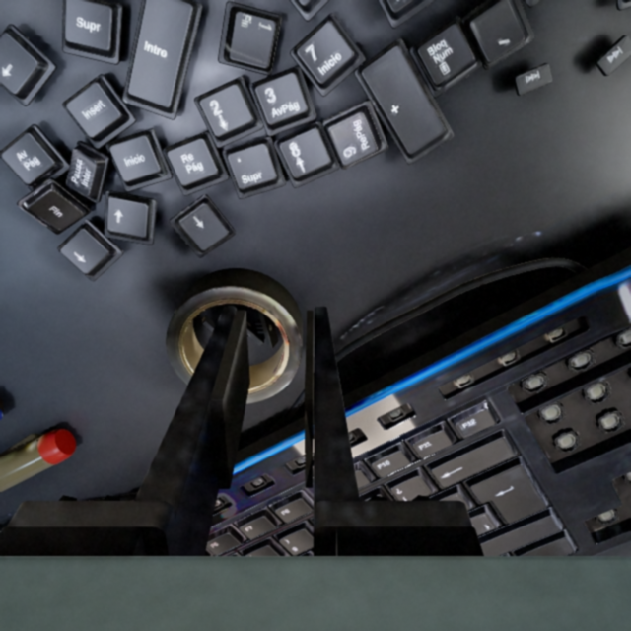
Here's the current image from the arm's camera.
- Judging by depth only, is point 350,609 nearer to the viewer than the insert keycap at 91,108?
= yes
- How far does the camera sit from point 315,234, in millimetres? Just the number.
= 212
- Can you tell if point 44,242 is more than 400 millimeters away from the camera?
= no
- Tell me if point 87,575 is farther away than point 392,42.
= no
